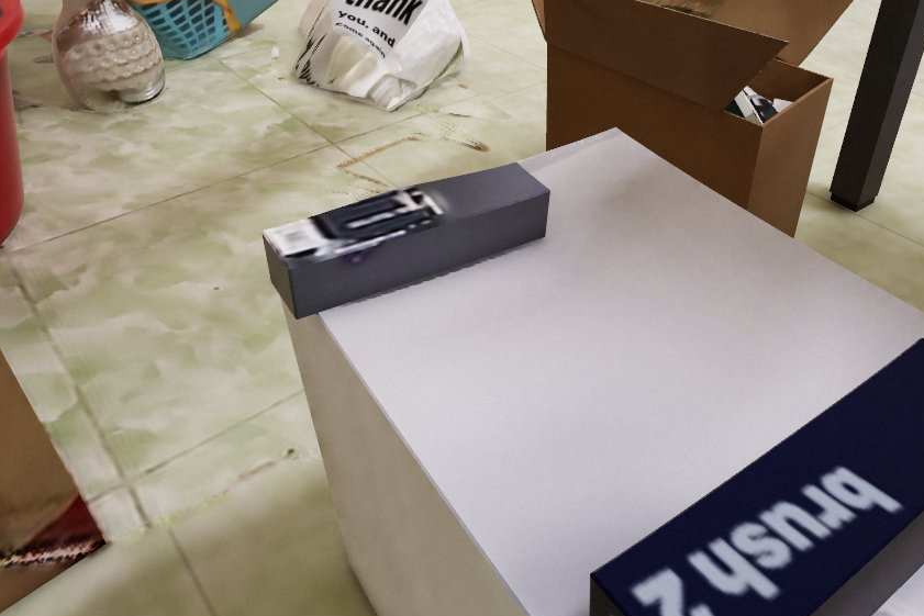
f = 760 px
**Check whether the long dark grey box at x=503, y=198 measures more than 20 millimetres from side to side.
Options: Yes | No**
Yes

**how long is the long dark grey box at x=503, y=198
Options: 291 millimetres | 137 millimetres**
137 millimetres

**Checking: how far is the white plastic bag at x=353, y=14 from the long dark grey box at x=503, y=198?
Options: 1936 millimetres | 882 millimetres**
882 millimetres

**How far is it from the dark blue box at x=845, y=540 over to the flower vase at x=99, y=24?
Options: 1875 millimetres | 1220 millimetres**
1220 millimetres

